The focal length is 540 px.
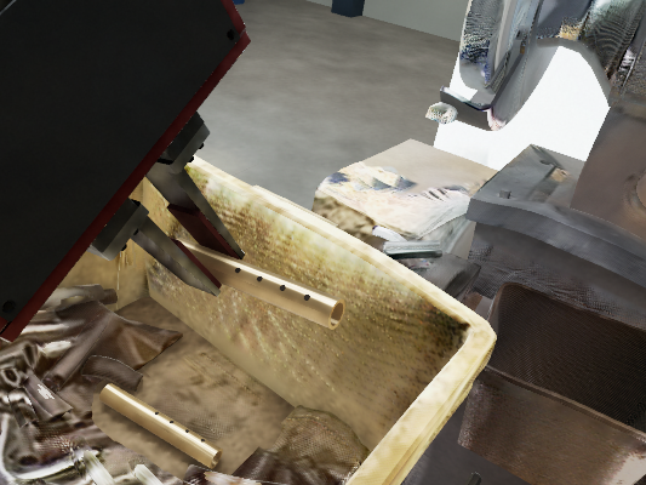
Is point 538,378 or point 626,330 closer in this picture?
point 626,330

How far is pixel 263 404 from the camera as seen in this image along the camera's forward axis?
43.2 cm

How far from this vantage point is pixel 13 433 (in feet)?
1.145

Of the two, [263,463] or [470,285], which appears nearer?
[263,463]

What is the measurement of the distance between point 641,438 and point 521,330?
153 mm

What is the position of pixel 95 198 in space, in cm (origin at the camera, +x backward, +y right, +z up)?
(-19.6, -8.4, 1.6)

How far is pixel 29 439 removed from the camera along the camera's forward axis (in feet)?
1.159

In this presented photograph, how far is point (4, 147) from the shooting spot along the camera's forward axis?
166 mm

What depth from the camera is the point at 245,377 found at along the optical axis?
45.2 centimetres

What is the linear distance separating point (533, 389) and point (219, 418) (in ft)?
0.906

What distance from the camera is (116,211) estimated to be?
208 mm

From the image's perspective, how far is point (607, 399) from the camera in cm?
56.6

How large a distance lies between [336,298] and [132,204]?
0.098 m

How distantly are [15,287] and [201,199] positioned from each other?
9.4 cm

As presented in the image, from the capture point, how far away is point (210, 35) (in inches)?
8.76

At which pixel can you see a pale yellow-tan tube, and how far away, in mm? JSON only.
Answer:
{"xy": [270, 285], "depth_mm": 258}

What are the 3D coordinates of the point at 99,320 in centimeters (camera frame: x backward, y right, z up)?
(-44.9, -18.8, -6.6)

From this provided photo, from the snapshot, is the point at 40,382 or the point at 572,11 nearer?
the point at 40,382
